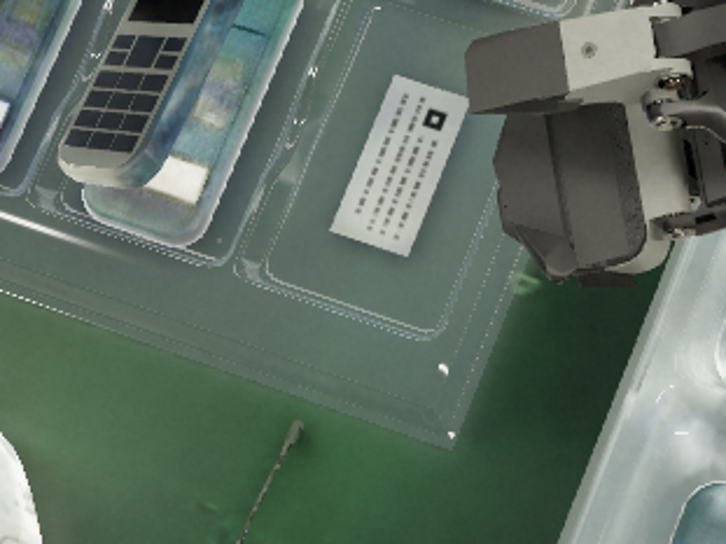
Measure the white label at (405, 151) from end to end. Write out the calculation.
Physical span ≈ 7.1 cm
Endpoints: (368, 243), (432, 86)
Apparent span = sqrt((432 - 368)^2 + (243 - 86)^2) = 170 px
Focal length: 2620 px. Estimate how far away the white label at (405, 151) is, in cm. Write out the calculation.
Distance from the camera = focal length * physical span / apparent span = 2620 * 7.1 / 170 = 109.4 cm
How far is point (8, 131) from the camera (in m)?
1.066
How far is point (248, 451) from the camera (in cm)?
102.5
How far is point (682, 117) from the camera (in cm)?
69.1
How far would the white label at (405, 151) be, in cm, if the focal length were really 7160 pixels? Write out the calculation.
Distance from the camera = focal length * physical span / apparent span = 7160 * 7.1 / 170 = 299.0 cm
